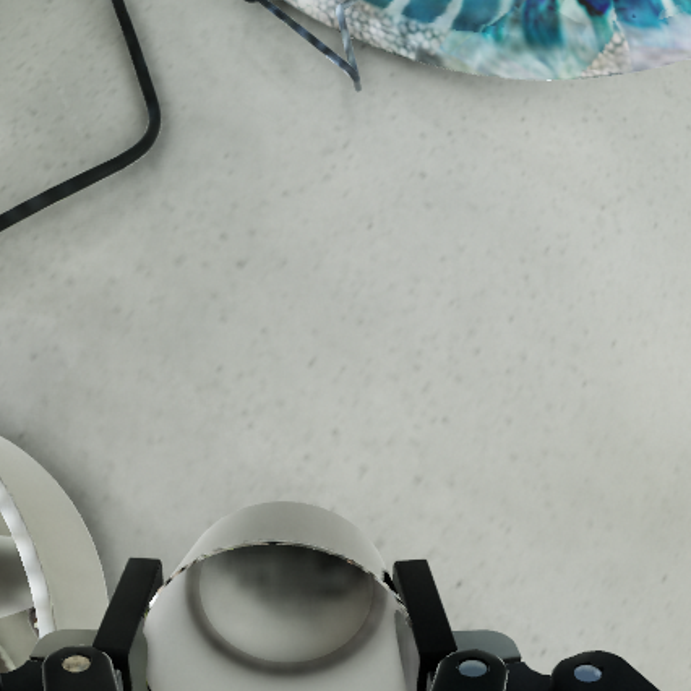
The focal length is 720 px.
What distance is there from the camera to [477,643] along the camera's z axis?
12.6cm

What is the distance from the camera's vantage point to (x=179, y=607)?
0.154m

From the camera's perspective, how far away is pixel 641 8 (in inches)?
11.46

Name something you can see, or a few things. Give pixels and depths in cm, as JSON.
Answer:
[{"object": "metal scoop", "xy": [240, 667], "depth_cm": 16.2}]

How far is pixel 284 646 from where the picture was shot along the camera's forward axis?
16.3 centimetres

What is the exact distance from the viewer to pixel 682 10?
0.916 ft
